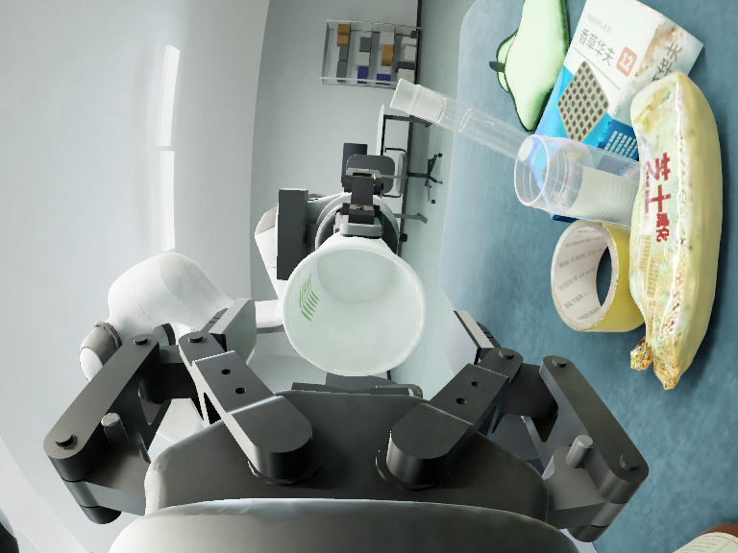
Question: Before approaching the clear tube, how far must I move horizontally and vertically to be lined up?
Answer: right: 94 mm, up: 91 mm

Question: Measure the gap from the fingertips to the white paper cup.
Answer: 85 mm

Question: Compute the x-y correction (gripper frame, no approach) needed to point the gripper at the spot at [566, 70].
Answer: right: 195 mm, up: 176 mm

Question: What is the forward (approach-axis) distance from the jaw tips to the clear tube?
Answer: 67 mm

